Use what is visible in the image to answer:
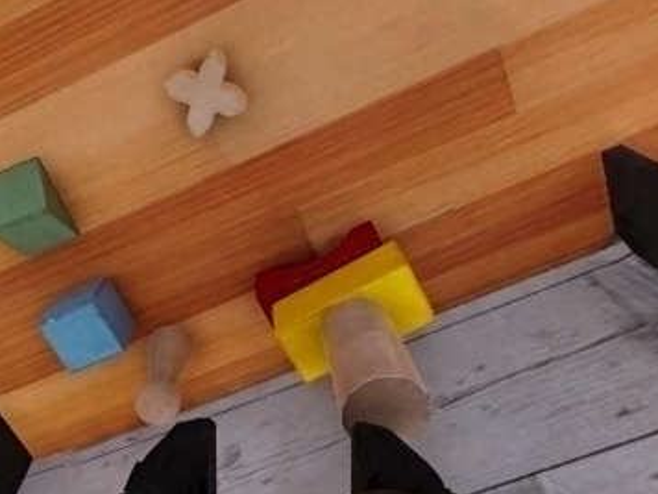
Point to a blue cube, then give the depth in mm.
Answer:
[80, 343], 282 mm

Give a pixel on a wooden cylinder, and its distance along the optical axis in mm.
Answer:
(370, 374), 202 mm

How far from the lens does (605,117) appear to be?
30.4 centimetres

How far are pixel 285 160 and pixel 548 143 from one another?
118mm

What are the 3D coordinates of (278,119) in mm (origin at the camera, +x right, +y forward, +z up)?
(-23, 288, 55)

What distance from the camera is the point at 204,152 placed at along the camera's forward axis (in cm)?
28.9

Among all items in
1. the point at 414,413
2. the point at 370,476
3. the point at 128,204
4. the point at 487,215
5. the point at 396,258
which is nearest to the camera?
the point at 370,476

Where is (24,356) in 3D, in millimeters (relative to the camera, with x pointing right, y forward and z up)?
(-156, 313, -56)

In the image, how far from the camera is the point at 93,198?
0.290 metres

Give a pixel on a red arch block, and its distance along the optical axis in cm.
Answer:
(281,285), 28.3 cm

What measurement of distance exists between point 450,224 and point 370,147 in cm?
5.4

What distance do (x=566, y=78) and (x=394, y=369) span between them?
16.4 centimetres

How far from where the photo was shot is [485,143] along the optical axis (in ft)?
0.991

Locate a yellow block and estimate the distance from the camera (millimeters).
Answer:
(304, 333), 260 millimeters

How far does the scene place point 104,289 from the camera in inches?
11.51

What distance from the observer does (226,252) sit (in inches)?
12.06

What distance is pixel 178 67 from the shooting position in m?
0.276

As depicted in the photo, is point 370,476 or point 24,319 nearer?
point 370,476

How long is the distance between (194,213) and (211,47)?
0.239 ft

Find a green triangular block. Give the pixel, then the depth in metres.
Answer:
[37,213], 0.270 metres

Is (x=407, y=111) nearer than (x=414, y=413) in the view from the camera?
No

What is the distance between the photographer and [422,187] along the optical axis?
0.306 meters
